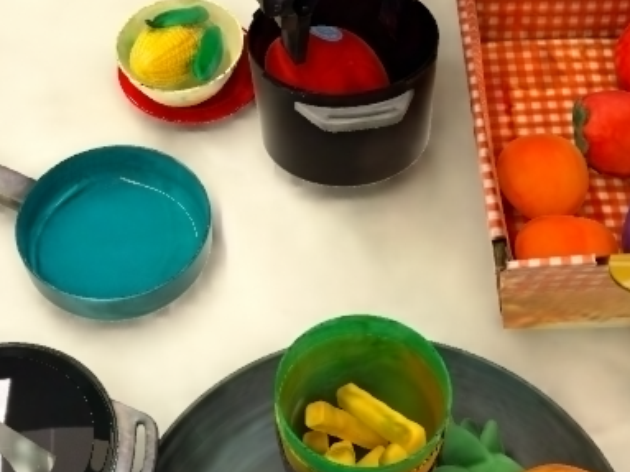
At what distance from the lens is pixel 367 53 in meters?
0.745

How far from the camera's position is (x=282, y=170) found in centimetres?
77.0

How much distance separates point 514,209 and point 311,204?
0.123 metres

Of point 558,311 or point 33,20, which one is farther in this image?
point 33,20

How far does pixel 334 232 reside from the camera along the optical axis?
2.433ft

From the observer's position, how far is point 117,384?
0.678 meters

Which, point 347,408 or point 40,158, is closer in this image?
point 347,408

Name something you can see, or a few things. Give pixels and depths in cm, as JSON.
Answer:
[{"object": "dark lid", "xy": [7, 423], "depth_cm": 55.8}, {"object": "teal pan", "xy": [124, 234], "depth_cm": 73.6}, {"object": "orange ball", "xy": [533, 191], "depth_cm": 70.4}, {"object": "red toy strawberry", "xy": [602, 137], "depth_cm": 72.8}]

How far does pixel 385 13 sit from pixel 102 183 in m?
0.202

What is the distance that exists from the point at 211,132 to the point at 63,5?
0.162 m

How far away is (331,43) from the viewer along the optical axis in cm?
73.3

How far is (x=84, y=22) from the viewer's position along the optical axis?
849mm

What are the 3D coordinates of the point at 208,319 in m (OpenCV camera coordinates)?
(-0.061, 0.048, 0.703)

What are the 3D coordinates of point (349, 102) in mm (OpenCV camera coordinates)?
(19, -75, 689)

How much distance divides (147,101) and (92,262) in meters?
0.124

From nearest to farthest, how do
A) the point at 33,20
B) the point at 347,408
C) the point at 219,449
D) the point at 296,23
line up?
the point at 347,408 → the point at 219,449 → the point at 296,23 → the point at 33,20

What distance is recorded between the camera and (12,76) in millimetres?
817

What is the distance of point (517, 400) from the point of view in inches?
25.36
